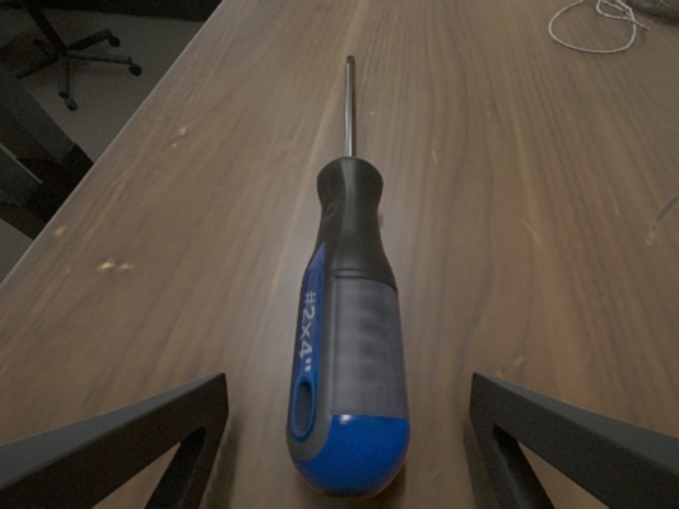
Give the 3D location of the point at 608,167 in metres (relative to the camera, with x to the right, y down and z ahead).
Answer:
(0.136, -0.044, 0.160)

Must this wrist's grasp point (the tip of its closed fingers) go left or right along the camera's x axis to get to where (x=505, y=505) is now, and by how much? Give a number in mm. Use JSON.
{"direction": "right", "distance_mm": 35}

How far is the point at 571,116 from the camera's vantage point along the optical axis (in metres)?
0.181

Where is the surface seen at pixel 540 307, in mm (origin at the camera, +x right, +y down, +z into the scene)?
(78, 20, 122)

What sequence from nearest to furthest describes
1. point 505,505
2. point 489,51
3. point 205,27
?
point 505,505, point 489,51, point 205,27

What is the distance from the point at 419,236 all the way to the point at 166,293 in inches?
4.19

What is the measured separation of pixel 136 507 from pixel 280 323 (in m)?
0.065

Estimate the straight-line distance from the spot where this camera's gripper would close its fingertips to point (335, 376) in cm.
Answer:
1.7

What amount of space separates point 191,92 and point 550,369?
0.758 feet

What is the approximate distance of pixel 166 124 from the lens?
0.601 feet

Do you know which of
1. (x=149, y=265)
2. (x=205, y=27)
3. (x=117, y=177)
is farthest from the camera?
(x=205, y=27)

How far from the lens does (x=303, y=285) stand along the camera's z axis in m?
0.103

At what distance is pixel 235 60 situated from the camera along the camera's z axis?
21.6 centimetres

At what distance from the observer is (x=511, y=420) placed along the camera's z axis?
69 millimetres

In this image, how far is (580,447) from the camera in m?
0.050

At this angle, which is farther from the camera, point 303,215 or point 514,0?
point 514,0

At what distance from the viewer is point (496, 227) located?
0.467ft

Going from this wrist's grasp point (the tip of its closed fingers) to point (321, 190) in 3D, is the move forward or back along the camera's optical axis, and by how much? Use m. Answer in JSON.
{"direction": "forward", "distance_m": 0.036}

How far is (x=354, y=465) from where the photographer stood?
0.071 metres

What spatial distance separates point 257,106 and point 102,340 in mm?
143

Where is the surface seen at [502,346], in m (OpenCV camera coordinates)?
(0.059, 0.033, 0.115)

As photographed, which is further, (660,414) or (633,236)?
(633,236)

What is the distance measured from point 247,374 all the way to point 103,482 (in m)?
0.064

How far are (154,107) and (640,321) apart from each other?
0.843 ft

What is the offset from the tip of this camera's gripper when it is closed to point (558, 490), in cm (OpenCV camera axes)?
(6.1, 2.9, 0.0)

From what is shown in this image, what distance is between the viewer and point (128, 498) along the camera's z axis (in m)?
0.095

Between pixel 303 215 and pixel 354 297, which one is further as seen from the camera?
pixel 303 215
